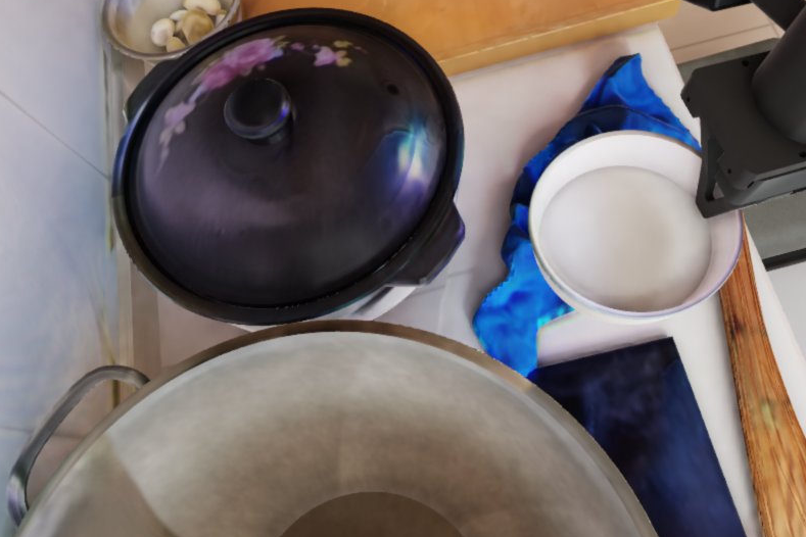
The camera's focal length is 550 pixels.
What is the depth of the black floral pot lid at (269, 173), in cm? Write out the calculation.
True span ≈ 25.0 cm
Edges: (144, 241), (431, 86)
Span in pixels = √((431 − 144)² + (241 − 86)²) = 326 px
Distance = focal length × true span ÷ span in pixels = 550 × 25.0 ÷ 326 = 42.2 cm
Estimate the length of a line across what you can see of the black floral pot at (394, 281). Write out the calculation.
True span ≈ 27.8 cm
Edges: (111, 185), (463, 151)
Span in pixels = √((463 − 111)² + (185 − 151)²) = 354 px
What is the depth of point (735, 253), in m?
0.333
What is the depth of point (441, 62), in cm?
54.7
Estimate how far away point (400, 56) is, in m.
0.443
